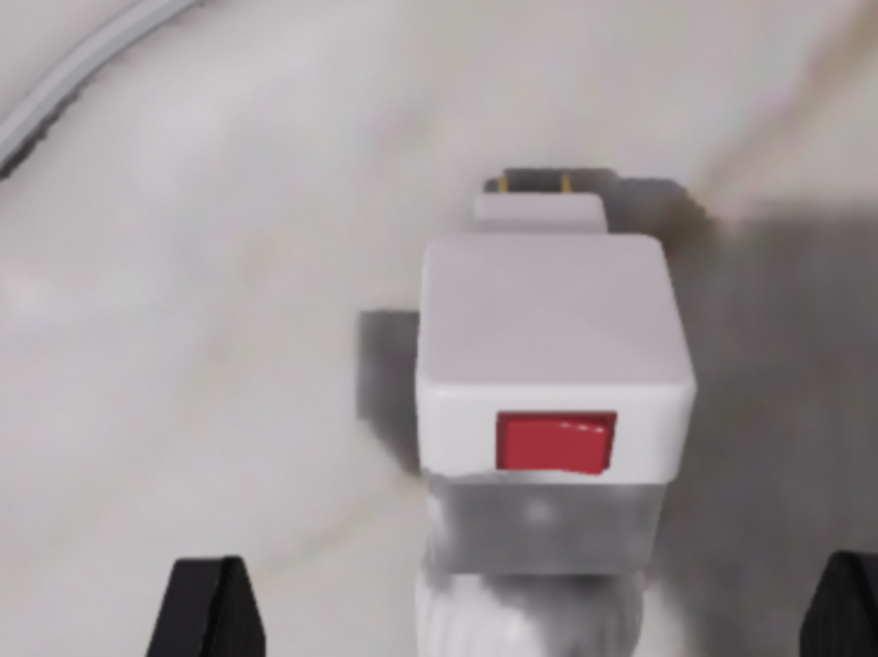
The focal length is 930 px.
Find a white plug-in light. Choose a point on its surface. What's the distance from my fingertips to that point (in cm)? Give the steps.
Where the fingertips would meet: pixel (532, 544), depth ≈ 12.5 cm
White plug-in light: pixel (513, 394), depth ≈ 13.4 cm
Forward = object depth - fingertip depth = 13.4 - 12.5 = 0.9 cm
Right of the fingertips ≈ -0.2 cm
Down from the fingertips ≈ -2.1 cm
Distance = sqrt(forward^2 + right^2 + down^2) = sqrt(0.9^2 + (-0.2)^2 + (-2.1)^2) = 2.3 cm
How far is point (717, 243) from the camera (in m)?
0.201
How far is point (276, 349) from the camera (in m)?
0.211
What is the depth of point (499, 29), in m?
0.181
